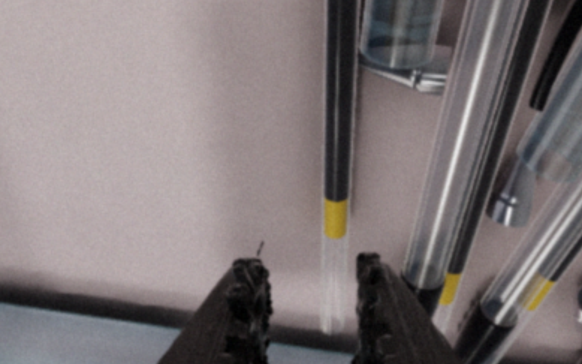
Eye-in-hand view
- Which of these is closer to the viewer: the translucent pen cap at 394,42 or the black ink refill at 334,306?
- Of the translucent pen cap at 394,42 and the black ink refill at 334,306, the shallower in depth is the translucent pen cap.
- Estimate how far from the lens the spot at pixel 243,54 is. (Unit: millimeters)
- From where the picture was taken, the spot at pixel 243,54 is about 117 mm away.
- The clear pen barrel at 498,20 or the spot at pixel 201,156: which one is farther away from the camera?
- Of the clear pen barrel at 498,20 and the spot at pixel 201,156, the one farther from the camera is the spot at pixel 201,156.
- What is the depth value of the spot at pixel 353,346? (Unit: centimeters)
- The spot at pixel 353,346 sits 16.8 cm from the camera.
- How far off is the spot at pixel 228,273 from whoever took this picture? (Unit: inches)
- The camera sees the spot at pixel 228,273 at a depth of 3.6 in.
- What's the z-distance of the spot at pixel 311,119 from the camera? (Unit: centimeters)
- The spot at pixel 311,119 has a depth from the camera of 12.5 cm.
